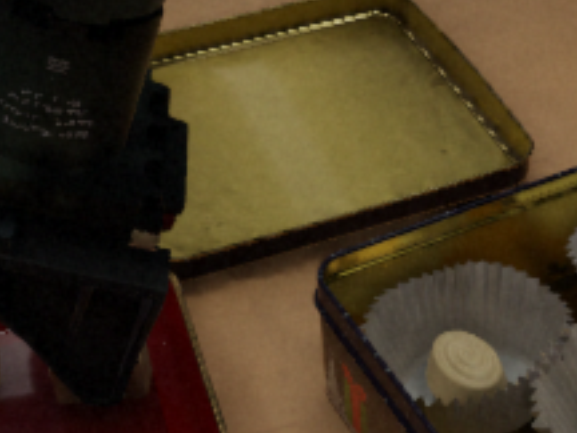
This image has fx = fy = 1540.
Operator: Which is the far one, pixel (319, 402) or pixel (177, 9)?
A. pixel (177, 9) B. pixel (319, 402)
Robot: A
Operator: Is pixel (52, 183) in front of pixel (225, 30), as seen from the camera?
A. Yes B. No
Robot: A
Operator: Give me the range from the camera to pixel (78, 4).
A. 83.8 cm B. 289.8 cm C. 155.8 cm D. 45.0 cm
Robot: D
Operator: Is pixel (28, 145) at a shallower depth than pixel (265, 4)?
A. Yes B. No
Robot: A
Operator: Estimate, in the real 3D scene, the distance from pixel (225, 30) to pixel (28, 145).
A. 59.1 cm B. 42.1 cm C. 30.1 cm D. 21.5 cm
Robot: C
